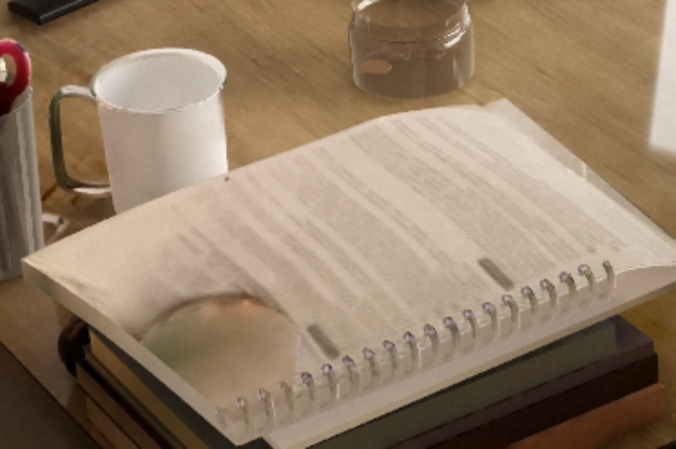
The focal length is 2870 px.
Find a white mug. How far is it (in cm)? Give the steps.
Location: (151, 125)
Edge pixels: (50, 132), (224, 129)
Span in pixels = √((224 - 50)² + (132 - 129)²) = 174 px
Actual span ≈ 11.7 cm
Distance from the camera = focal length × actual span / span in pixels = 2870 × 11.7 / 174 = 193.0 cm
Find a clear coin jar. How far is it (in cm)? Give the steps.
Location: (401, 37)
Edge pixels: (347, 38), (473, 38)
Span in pixels = 473 - 347 = 126 px
Actual span ≈ 8.6 cm
Distance from the camera = focal length × actual span / span in pixels = 2870 × 8.6 / 126 = 195.9 cm
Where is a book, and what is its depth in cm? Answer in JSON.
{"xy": [459, 393], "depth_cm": 154.6}
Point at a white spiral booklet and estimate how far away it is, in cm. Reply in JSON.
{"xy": [385, 219], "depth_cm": 165.4}
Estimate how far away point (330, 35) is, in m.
2.073
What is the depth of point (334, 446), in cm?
151.0
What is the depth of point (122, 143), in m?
1.798
